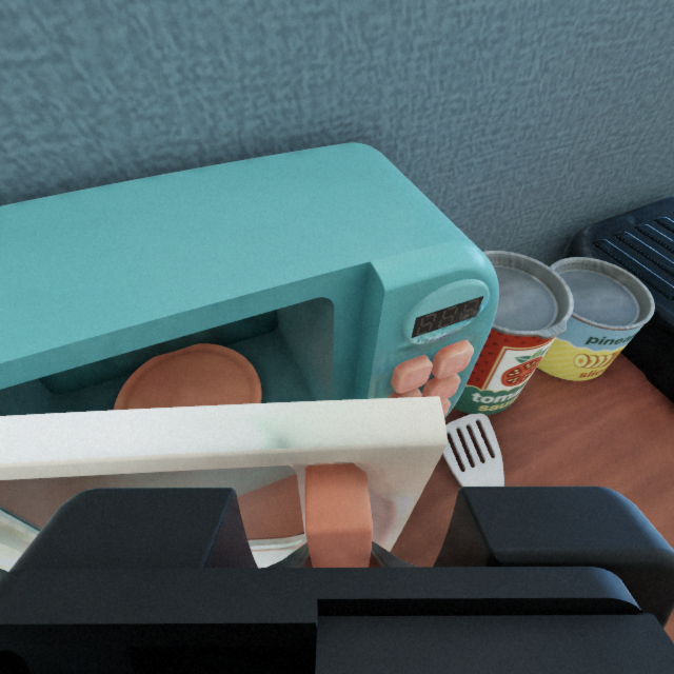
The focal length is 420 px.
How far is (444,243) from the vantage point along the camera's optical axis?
15.0 cm

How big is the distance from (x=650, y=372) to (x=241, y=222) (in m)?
0.294

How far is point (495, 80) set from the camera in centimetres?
22.5

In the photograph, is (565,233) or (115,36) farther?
(565,233)

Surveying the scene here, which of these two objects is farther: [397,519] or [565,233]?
[565,233]

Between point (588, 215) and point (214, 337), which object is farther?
point (588, 215)

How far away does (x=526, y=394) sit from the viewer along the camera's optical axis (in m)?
0.286

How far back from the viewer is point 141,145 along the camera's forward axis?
178mm

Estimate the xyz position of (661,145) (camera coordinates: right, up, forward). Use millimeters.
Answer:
(251, 147, 326)

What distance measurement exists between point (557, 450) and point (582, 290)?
107 millimetres

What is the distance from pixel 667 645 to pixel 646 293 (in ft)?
0.977

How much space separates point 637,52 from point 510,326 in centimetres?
18.6

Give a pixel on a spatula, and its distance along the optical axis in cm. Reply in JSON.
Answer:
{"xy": [472, 475], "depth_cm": 24.4}

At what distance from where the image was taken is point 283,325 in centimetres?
26.3

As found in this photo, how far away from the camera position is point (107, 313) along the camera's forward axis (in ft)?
0.407

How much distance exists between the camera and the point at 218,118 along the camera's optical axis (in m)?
0.182

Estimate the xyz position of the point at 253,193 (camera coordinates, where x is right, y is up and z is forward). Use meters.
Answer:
(-0.033, 0.057, 0.167)

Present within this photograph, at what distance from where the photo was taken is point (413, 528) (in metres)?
0.230
